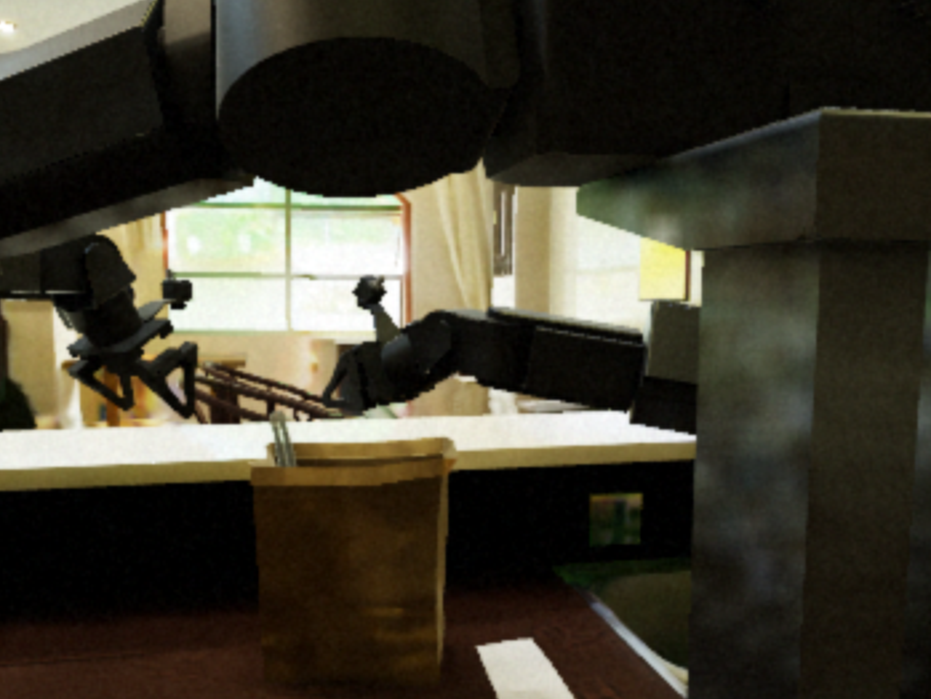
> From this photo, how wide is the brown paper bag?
Roughly 0.212 m
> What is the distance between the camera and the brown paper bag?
Roughly 0.908 m
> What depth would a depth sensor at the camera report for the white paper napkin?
Roughly 0.972 m
